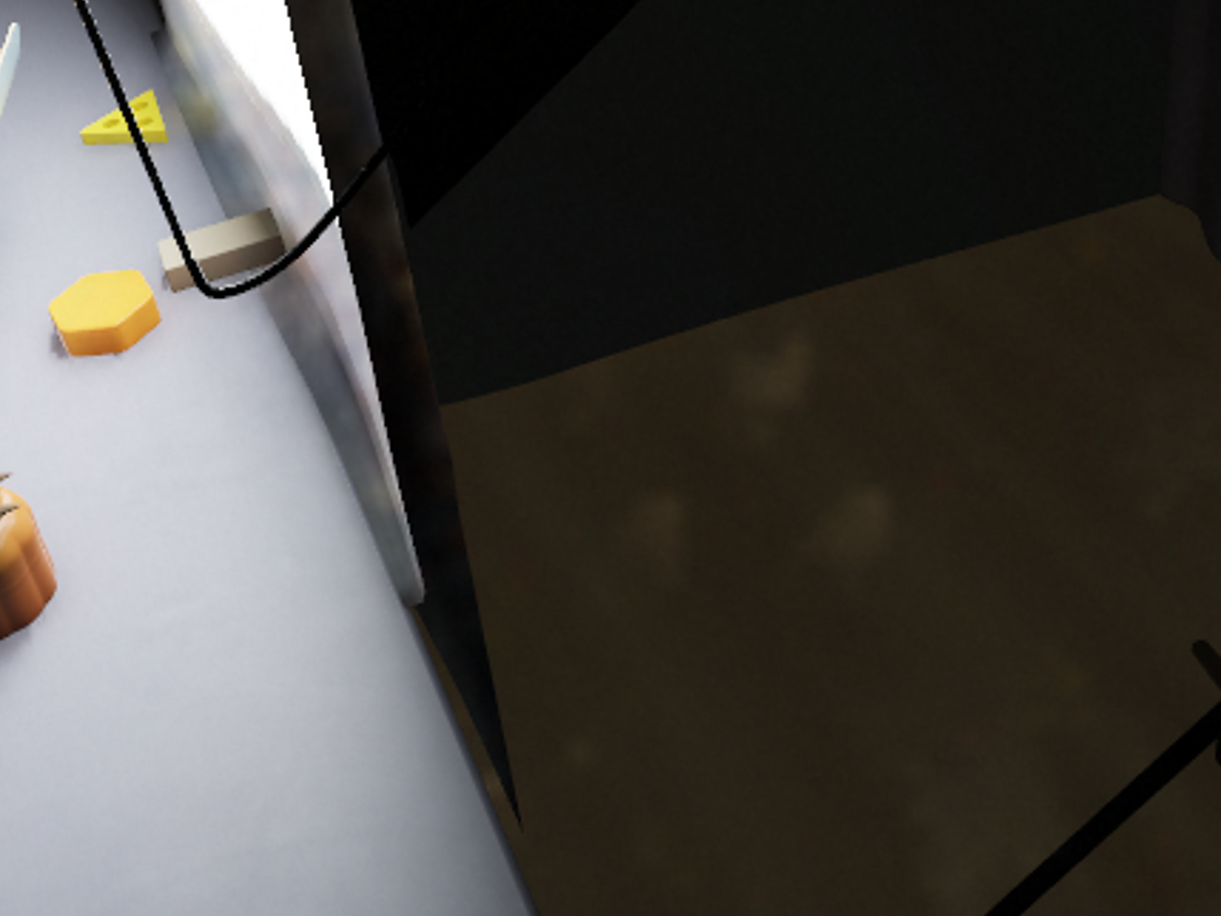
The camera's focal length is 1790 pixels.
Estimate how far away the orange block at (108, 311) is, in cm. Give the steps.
Actual size ≈ 4.8 cm
Opposite edges: (56, 332), (153, 294)
Size in pixels = √((153 − 56)² + (332 − 294)²) = 104 px
Depth = focal length × actual size ÷ size in pixels = 1790 × 4.8 ÷ 104 = 82.6 cm
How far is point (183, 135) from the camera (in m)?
0.990
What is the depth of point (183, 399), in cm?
79.7
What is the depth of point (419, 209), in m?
0.629
